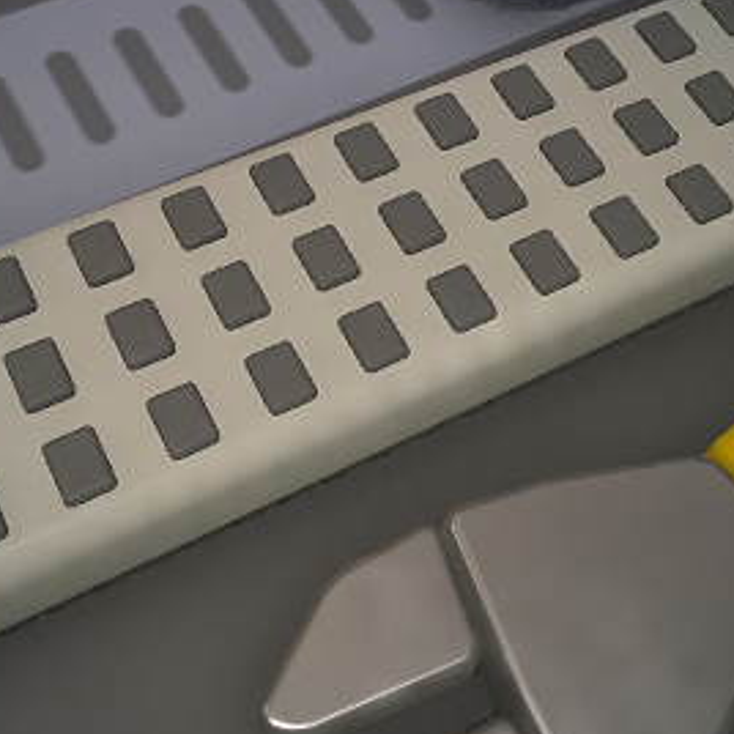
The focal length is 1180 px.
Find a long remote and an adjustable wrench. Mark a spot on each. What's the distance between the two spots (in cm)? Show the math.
Long remote: pixel (562, 204), depth ≈ 15.0 cm
Adjustable wrench: pixel (666, 562), depth ≈ 13.2 cm
Difference in the image plane ≈ 4.2 cm
Depth difference = 15.0 − 13.2 = 1.8 cm
Distance = √(difference in the image plane² + depth difference²) = √(4.2² + 1.8²) = 4.6 cm
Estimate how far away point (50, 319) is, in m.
0.14
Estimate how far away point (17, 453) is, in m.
0.13
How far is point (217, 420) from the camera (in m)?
0.13
